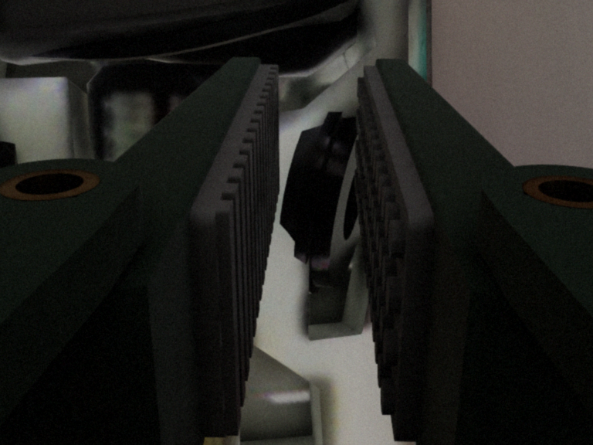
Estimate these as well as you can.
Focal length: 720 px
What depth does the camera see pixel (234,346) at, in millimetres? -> 61 millimeters
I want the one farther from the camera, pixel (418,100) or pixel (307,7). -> pixel (307,7)
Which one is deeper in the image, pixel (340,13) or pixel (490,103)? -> pixel (490,103)
